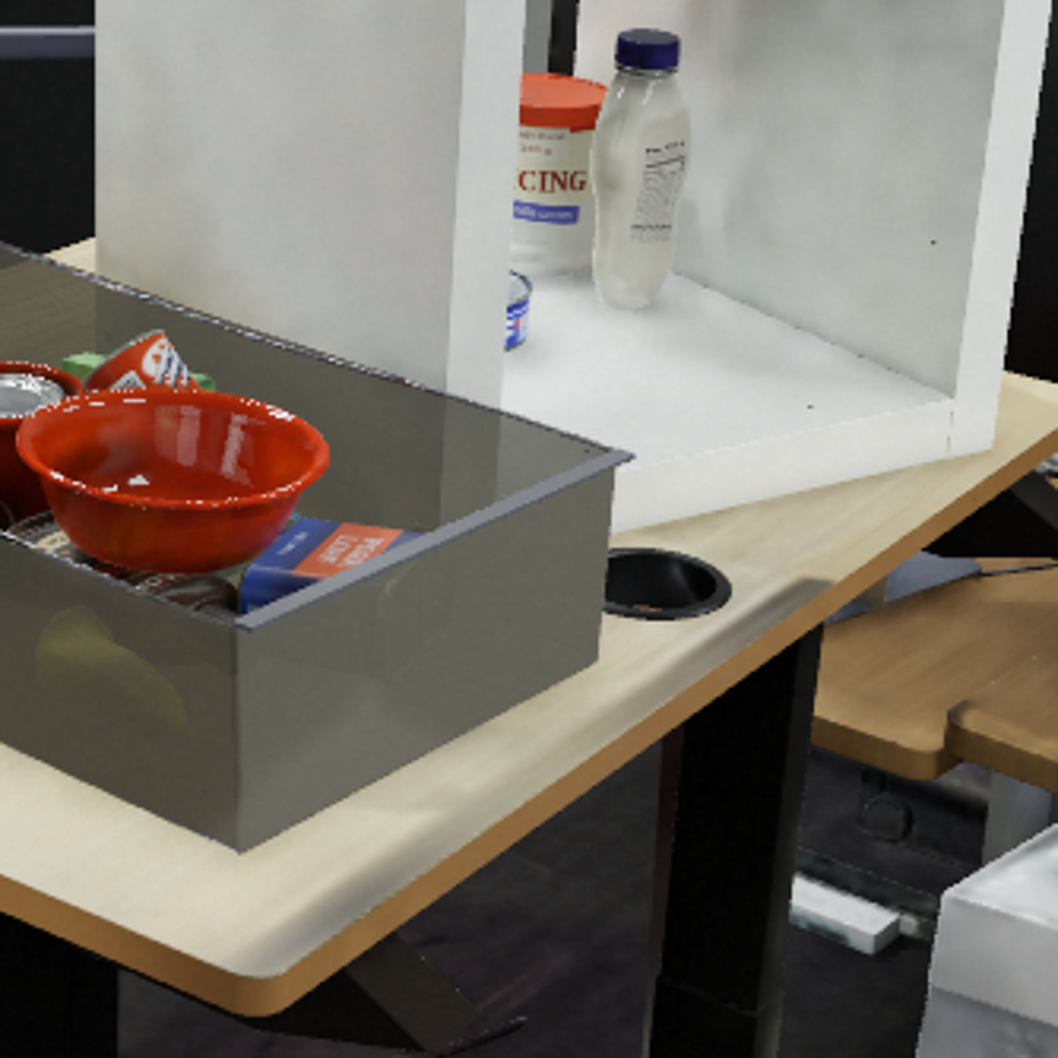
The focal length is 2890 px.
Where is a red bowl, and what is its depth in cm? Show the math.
Position in the image: (99, 467)
Endpoints: (41, 479), (316, 479)
Apparent span = 316 − 41 = 275 px
True span ≈ 13.6 cm
Depth = focal length × true span / apparent span = 2890 × 13.6 / 275 = 142.9 cm
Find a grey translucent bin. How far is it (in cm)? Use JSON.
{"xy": [197, 717], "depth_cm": 126.6}
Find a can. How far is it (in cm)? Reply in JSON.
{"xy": [1, 400], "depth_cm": 157.2}
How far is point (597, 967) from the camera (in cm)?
314.4
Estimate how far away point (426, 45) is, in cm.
147.4
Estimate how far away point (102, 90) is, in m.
1.785
